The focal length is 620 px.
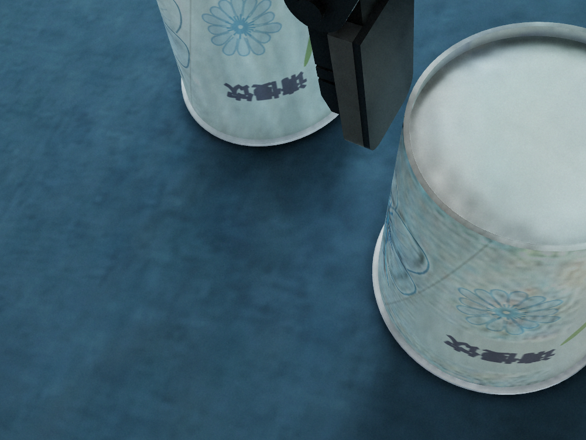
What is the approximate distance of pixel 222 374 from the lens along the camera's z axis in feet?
0.64

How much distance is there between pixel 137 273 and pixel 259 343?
50 millimetres

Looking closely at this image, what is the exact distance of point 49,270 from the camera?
0.723ft

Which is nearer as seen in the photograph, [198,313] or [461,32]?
[198,313]

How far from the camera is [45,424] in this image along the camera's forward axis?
19.6cm

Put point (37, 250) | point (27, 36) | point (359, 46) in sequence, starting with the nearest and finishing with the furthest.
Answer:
point (359, 46)
point (37, 250)
point (27, 36)

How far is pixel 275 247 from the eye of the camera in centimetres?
21.1

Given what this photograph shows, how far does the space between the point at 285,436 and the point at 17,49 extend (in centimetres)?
20.1

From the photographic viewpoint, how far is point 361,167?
0.718 feet

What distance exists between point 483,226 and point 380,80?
1.39 inches

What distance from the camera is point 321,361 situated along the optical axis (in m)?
0.19

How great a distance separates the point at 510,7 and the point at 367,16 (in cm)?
15.4

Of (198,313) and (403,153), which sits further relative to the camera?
(198,313)

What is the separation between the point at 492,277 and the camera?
0.408 feet

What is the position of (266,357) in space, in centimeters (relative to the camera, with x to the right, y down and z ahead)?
(-0.8, 4.3, 19.5)

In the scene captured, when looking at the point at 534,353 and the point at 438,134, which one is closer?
the point at 438,134

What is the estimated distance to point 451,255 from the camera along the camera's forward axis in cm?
12.7

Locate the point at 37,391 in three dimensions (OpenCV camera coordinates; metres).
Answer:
(-0.082, 0.055, 0.201)

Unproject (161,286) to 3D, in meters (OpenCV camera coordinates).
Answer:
(-0.044, 0.022, 0.211)

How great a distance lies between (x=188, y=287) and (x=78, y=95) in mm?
101

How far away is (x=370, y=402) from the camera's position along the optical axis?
0.18 metres

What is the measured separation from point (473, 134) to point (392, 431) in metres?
0.09

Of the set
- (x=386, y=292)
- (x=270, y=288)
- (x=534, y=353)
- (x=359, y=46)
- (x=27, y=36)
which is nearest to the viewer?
(x=359, y=46)
